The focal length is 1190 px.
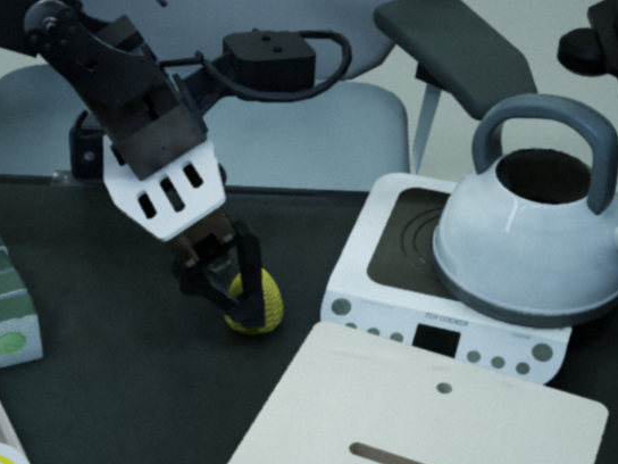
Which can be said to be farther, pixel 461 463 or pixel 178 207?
pixel 178 207

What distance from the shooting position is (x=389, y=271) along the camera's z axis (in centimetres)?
76.4

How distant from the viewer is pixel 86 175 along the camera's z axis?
2.891 ft

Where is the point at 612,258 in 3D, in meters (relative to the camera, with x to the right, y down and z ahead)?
(0.182, 0.016, 0.716)

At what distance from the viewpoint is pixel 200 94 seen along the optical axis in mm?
686

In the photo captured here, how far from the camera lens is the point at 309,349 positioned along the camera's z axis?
591 millimetres

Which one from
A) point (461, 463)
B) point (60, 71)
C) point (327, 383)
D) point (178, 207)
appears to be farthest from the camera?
point (178, 207)

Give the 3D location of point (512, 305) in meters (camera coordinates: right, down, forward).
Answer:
(0.122, 0.044, 0.717)

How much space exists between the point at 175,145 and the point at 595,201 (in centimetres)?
24.9

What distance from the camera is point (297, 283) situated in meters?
0.806

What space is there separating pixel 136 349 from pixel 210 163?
14.7cm

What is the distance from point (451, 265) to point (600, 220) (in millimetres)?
93

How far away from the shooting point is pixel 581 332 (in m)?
0.775

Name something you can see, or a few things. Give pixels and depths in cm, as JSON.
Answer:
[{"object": "white toy kettle", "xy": [556, 229], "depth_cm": 70.4}, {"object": "dark green ridged block", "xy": [0, 257], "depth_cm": 75.8}]

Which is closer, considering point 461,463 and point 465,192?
point 461,463

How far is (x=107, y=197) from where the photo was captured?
0.878 metres

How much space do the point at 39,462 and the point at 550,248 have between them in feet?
1.047

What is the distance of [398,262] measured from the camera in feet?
2.533
